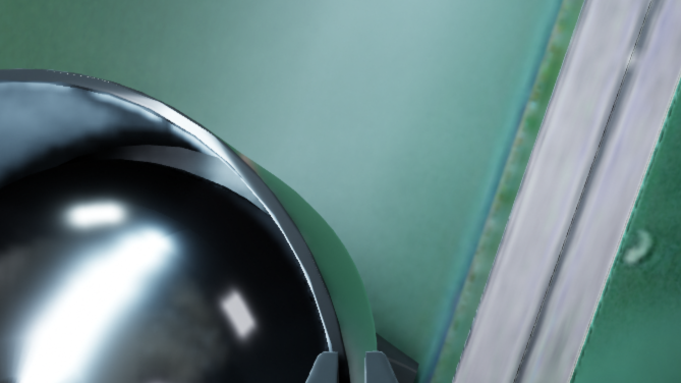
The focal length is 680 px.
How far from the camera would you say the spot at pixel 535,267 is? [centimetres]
28.5 cm
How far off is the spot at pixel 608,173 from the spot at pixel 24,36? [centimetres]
27.6 cm
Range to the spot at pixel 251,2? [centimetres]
31.5 cm
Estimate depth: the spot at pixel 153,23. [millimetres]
323 mm
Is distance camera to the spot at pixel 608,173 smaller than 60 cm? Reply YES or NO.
YES
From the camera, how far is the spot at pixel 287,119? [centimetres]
31.1 cm
